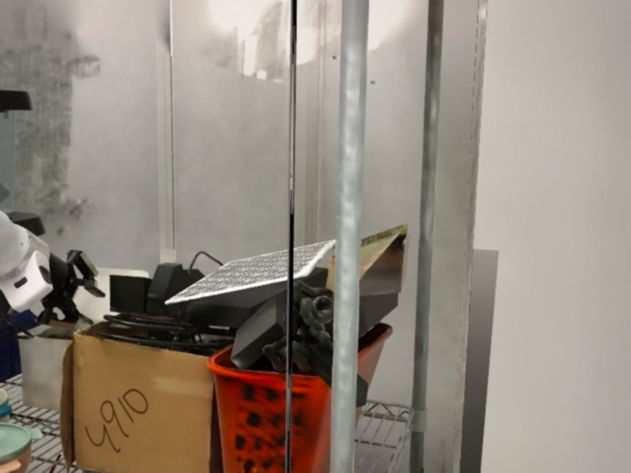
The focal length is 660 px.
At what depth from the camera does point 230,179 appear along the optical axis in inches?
75.15

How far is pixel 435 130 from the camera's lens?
3.680ft

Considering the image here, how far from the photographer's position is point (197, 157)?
1927 mm

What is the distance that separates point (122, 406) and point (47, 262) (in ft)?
0.869

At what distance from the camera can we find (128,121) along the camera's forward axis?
197.2 centimetres

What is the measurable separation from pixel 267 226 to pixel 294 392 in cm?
111.8

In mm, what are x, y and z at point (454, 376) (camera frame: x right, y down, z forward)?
(385, 387, 1812)

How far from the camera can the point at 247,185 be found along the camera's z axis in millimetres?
1897

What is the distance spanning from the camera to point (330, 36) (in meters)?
1.765

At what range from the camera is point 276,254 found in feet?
3.645

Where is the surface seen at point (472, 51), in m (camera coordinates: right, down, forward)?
(0.401, -0.472, 1.671)

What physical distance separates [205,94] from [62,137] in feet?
1.670

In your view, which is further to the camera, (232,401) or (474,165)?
(474,165)

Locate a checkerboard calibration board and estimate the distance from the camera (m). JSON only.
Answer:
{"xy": [257, 267], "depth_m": 1.000}

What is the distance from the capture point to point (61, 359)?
3.827ft

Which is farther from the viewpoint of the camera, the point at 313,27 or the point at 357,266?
the point at 313,27

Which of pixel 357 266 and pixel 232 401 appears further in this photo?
pixel 232 401

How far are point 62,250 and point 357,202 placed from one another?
1.681 m
